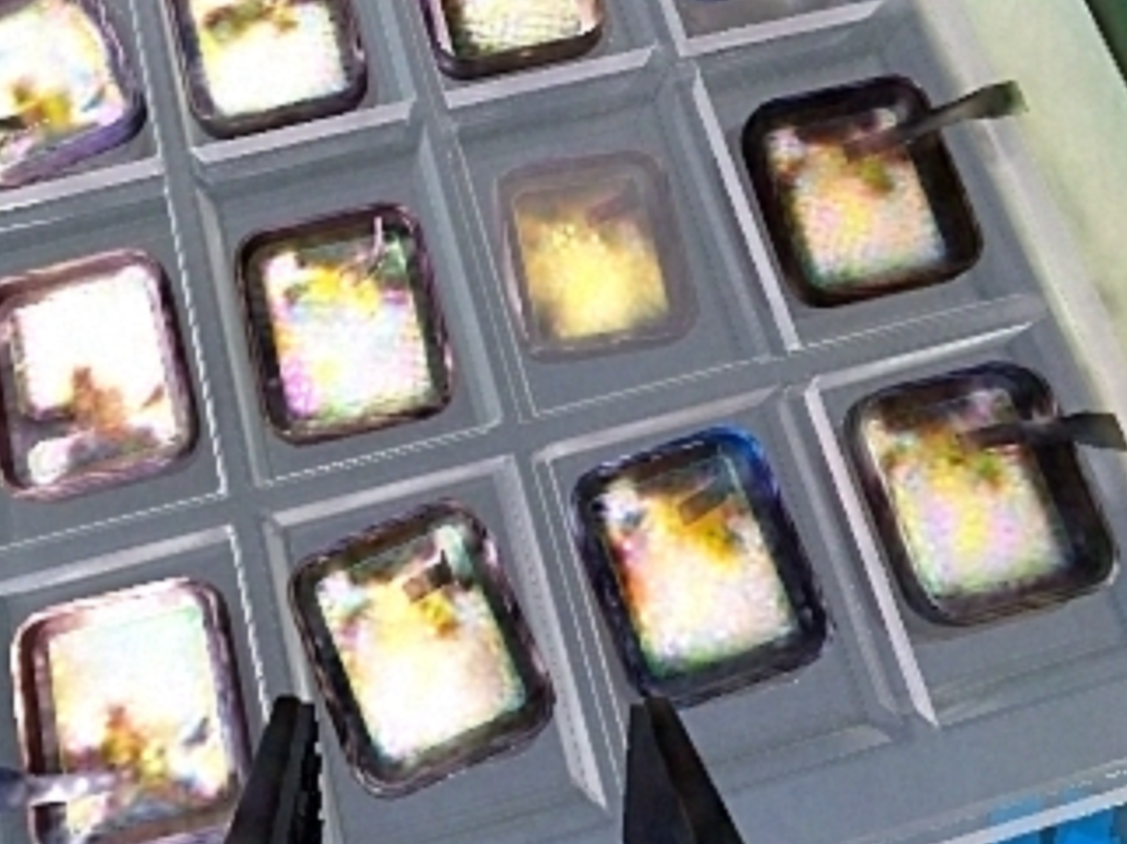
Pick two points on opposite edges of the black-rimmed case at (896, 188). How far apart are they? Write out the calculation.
Actual size ≈ 4.8 cm
Endpoints: (873, 77), (918, 290)
Size in pixels = √((918 − 873)² + (290 − 77)²) = 218 px
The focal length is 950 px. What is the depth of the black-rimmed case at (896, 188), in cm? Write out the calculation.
Depth = focal length × actual size ÷ size in pixels = 950 × 4.8 ÷ 218 = 20.9 cm
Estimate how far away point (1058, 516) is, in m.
0.183
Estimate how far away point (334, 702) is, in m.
0.171
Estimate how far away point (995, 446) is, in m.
0.185
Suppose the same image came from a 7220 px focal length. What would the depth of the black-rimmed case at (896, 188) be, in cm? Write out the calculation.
Depth = focal length × actual size ÷ size in pixels = 7220 × 4.8 ÷ 218 = 159.0 cm
